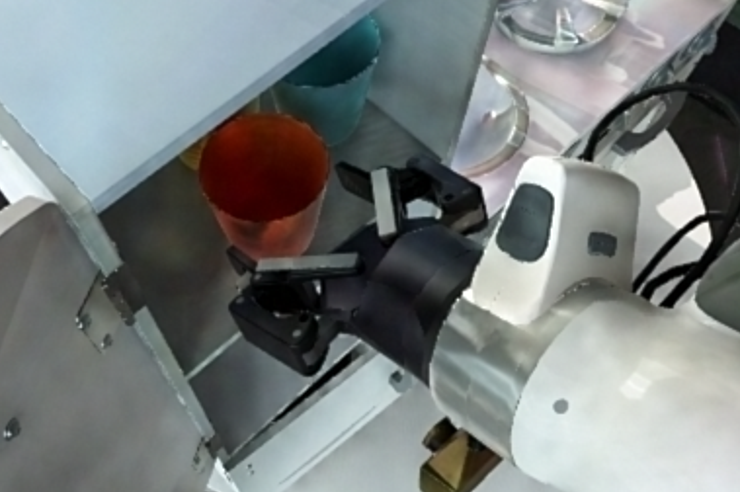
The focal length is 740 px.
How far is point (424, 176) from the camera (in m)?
0.43
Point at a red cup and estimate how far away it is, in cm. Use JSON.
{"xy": [258, 204], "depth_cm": 51.7}
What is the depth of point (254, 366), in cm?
71.9
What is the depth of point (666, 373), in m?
0.25
